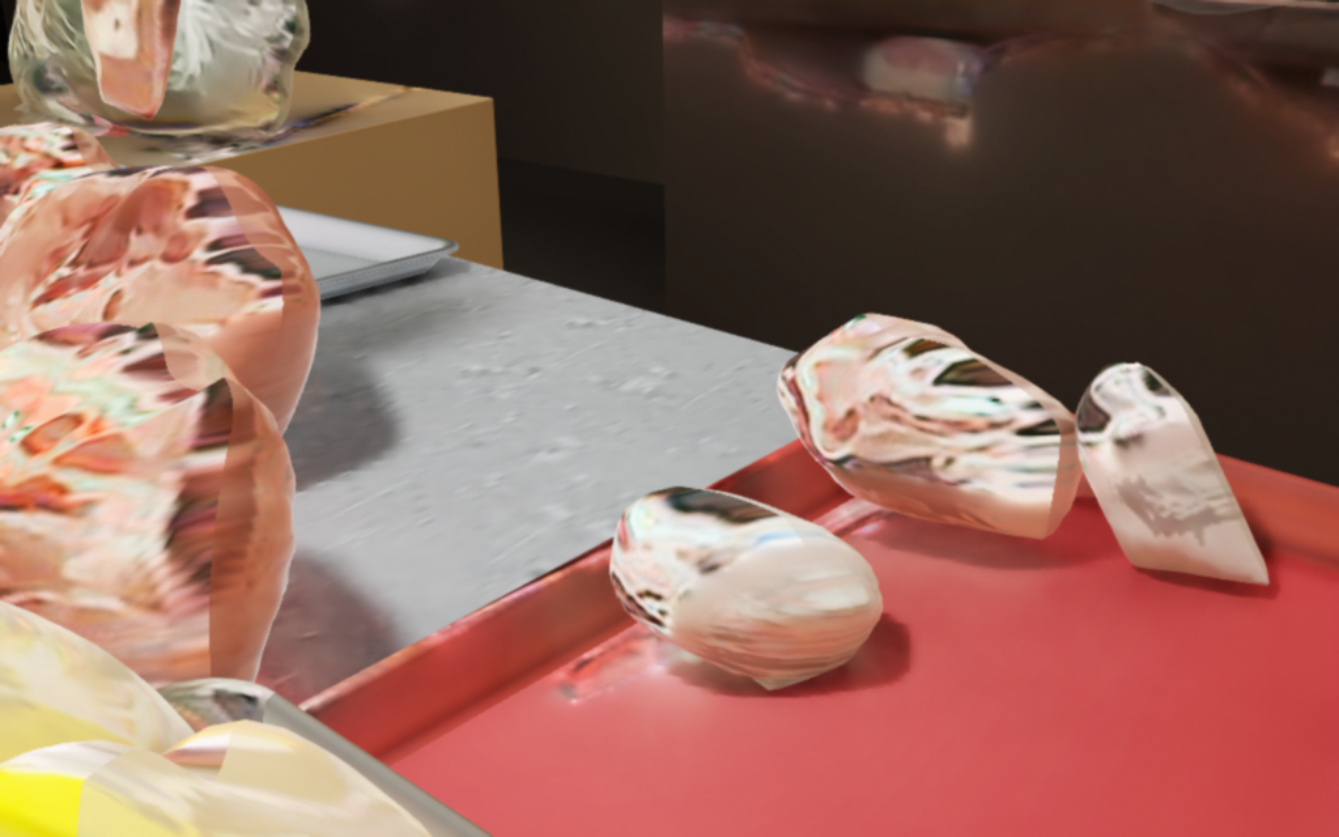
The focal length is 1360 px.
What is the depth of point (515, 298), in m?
1.010
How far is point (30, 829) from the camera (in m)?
0.232
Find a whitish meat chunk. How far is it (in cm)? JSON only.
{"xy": [1130, 427], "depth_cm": 59.9}
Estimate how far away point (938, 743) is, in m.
0.514
